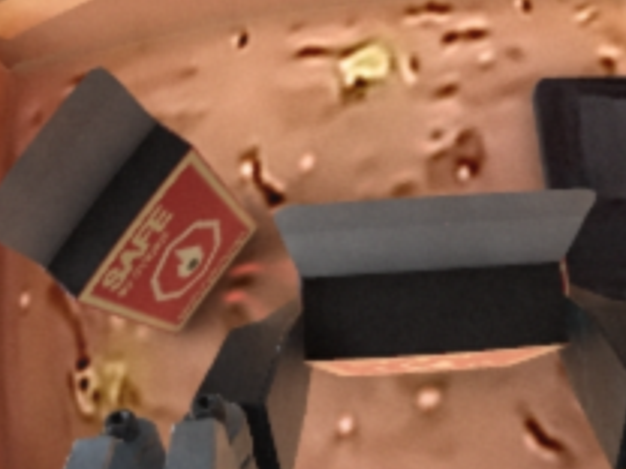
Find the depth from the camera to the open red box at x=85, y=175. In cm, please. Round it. 15 centimetres
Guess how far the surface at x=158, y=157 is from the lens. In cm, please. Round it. 16 centimetres
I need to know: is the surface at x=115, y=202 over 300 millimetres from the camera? no
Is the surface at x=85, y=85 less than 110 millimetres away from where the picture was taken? no
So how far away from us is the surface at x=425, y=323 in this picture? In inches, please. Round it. 4 inches
